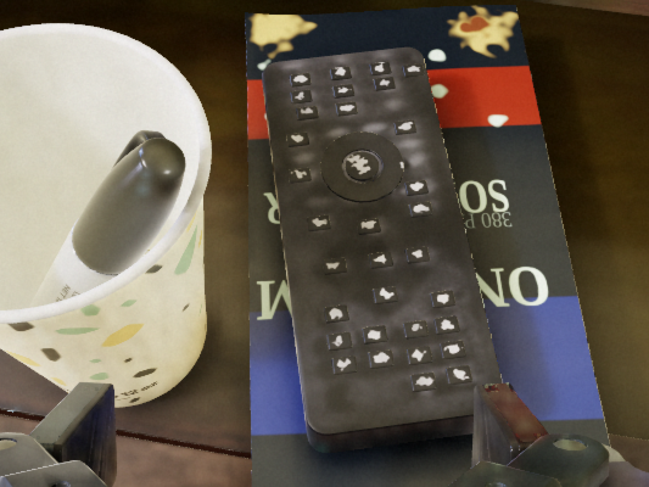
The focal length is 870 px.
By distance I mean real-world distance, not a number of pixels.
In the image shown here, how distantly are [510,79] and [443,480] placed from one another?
0.505ft

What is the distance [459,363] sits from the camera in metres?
0.249

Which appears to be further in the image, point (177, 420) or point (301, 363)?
point (177, 420)

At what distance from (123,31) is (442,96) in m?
0.149

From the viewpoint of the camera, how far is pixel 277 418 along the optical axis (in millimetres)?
267

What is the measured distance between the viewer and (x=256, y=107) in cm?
32.4

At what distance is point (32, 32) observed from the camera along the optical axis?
0.236 meters

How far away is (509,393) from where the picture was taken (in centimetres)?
17.1

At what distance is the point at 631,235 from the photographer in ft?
1.083

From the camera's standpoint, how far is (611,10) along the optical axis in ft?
1.256

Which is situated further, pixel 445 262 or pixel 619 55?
pixel 619 55

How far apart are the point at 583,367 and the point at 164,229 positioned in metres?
0.147

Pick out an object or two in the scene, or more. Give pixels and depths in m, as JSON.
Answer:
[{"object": "remote control", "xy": [330, 134], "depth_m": 0.287}]

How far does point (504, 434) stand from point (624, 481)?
21 mm

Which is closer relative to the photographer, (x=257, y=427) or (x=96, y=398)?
(x=96, y=398)

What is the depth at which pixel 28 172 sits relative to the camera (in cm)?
27.5

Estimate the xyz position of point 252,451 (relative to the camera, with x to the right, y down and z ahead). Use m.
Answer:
(-0.022, 0.063, 0.261)

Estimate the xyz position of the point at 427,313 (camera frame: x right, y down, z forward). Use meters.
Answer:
(0.031, 0.021, 0.256)
